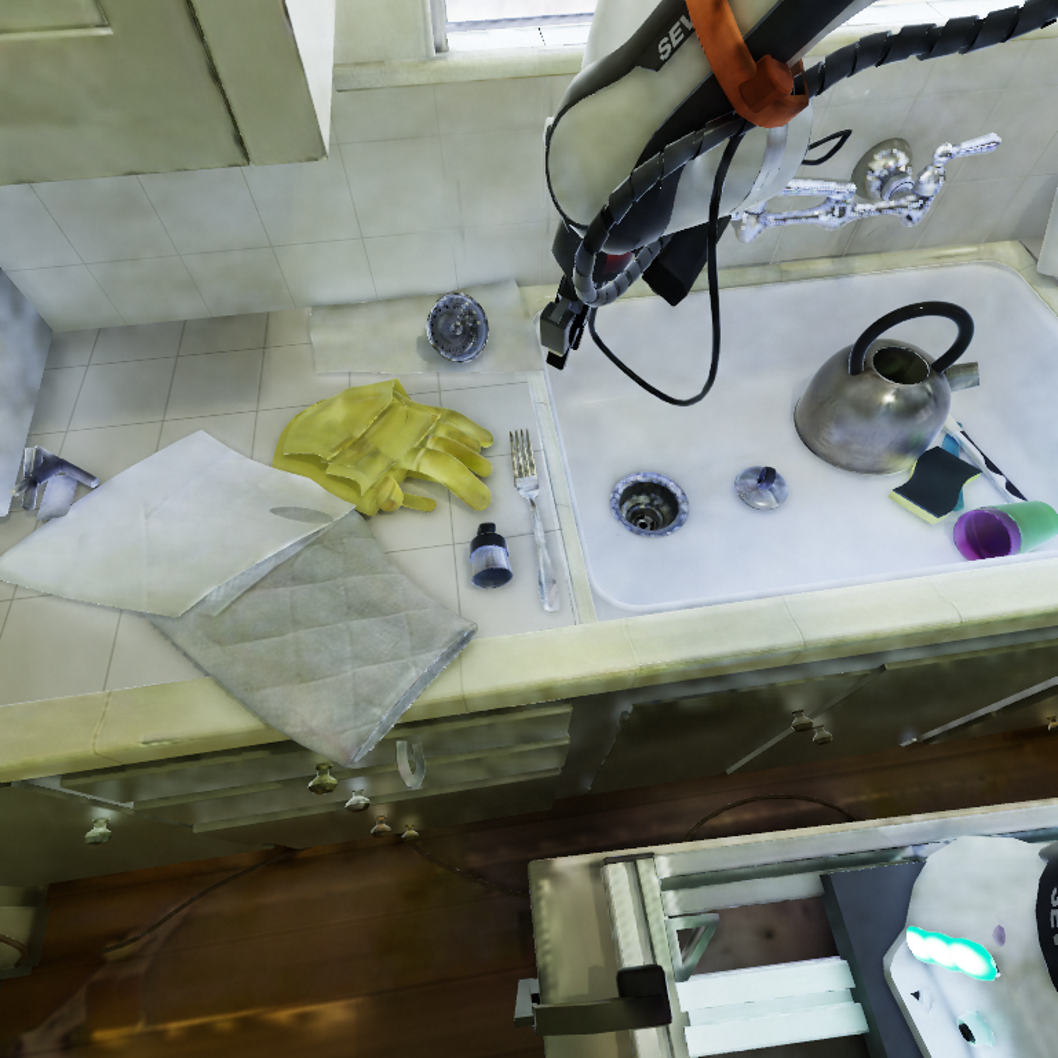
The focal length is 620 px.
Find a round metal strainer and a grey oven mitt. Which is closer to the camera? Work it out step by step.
Round metal strainer: pixel (451, 329), depth ≈ 75.6 cm
Grey oven mitt: pixel (338, 682), depth ≈ 52.2 cm
Comparison: 52.2 < 75.6
Closer: grey oven mitt
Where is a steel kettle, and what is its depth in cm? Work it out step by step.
Location: (876, 434)
Edge pixels: (846, 345), (943, 426)
Size in pixels = √((943 - 846)² + (426 - 345)²) = 126 px
True size ≈ 17.0 cm
Distance = focal length · true size / size in pixels = 620 · 17.0 / 126 = 83.7 cm
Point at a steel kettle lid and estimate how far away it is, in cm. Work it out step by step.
Location: (756, 488)
Edge pixels: (734, 487), (787, 487)
Size in pixels = 787 - 734 = 53 px
True size ≈ 7.4 cm
Distance = focal length · true size / size in pixels = 620 · 7.4 / 53 = 86.6 cm
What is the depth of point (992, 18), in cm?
26.1
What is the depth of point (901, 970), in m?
0.390
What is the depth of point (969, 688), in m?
0.864
